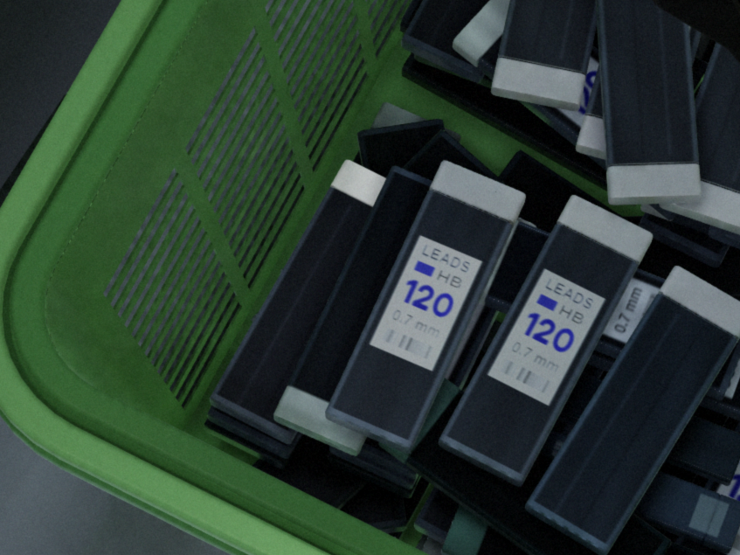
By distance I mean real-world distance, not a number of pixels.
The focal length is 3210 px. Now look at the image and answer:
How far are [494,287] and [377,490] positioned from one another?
0.084 metres

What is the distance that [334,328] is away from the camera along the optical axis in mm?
1111

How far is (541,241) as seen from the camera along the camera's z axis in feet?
3.680

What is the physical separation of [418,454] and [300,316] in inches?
2.61

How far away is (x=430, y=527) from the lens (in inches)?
43.48

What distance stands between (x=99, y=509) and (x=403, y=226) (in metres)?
0.150

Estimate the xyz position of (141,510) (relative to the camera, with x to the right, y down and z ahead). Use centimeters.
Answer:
(-8.2, 8.3, 114.9)

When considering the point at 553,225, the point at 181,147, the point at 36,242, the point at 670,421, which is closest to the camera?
the point at 36,242

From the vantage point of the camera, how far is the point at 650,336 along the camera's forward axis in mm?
1103

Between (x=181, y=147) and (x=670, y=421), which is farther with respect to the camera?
(x=670, y=421)

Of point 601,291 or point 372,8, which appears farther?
point 372,8

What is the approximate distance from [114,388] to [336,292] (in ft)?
0.332

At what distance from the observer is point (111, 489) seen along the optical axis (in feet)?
3.108

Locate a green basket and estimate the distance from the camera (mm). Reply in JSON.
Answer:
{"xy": [121, 164], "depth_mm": 979}

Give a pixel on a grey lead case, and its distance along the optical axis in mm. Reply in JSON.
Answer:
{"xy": [411, 328], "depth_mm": 1103}

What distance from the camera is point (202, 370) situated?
1.166 meters

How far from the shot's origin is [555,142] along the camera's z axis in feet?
3.884

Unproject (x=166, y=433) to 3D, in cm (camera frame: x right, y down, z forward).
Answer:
(-6.0, 4.6, 94.1)

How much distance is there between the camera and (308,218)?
1.182 metres
